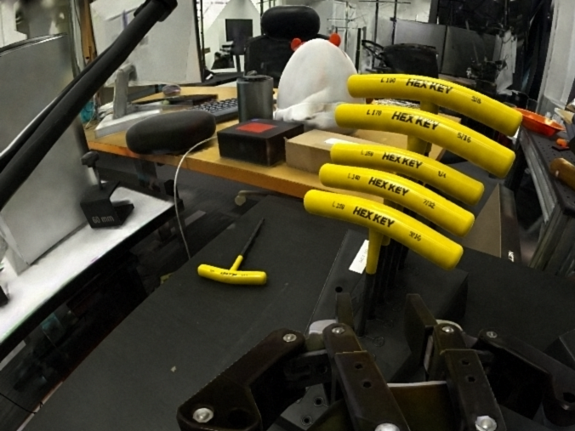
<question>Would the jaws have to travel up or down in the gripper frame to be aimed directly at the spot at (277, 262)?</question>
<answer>To aim directly at the spot at (277, 262), the end effector must shift, in its own frame, down.</answer>
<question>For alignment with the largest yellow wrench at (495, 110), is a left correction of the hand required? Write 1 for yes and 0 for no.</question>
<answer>0</answer>
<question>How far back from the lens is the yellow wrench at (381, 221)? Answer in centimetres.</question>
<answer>Close to 17.3 centimeters.</answer>
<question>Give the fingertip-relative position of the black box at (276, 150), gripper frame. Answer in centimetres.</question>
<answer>It needs 11.1 centimeters to the left, 9.8 centimeters up and 39.3 centimeters forward.</answer>
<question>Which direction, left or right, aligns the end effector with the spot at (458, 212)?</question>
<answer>Going by the photo, right.</answer>
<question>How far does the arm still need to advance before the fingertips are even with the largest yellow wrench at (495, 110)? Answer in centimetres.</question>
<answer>3.9 centimeters from the fingertips.</answer>
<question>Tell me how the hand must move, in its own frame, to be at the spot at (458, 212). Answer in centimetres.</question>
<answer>The fingertips will meet the spot at (458, 212) after a gripper-frame move of 4.6 centimeters to the right, 5.1 centimeters up and 1.4 centimeters forward.</answer>
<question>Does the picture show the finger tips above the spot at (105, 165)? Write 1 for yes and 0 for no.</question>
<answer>0.</answer>
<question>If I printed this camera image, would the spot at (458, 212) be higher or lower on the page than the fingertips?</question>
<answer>The spot at (458, 212) is higher in the camera image.</answer>
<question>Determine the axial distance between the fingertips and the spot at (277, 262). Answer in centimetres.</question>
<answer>Still 19.1 centimeters.</answer>
